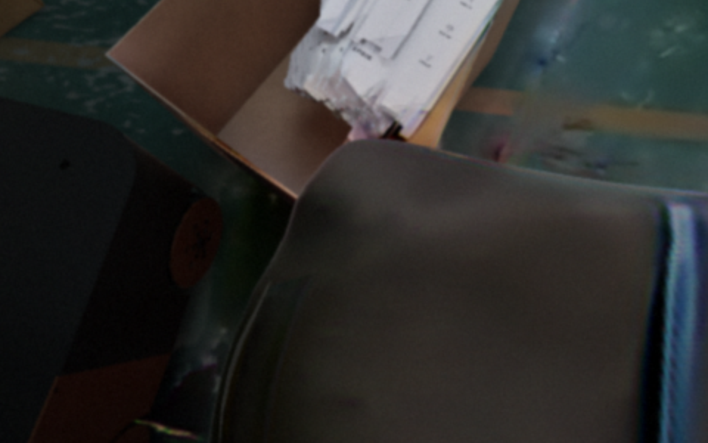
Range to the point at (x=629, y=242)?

Depth: 7.5in.

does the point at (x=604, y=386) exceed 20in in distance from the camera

Nope

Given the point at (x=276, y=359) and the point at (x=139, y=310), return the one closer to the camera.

Going with the point at (x=276, y=359).

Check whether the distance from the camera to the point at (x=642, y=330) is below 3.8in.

Nope

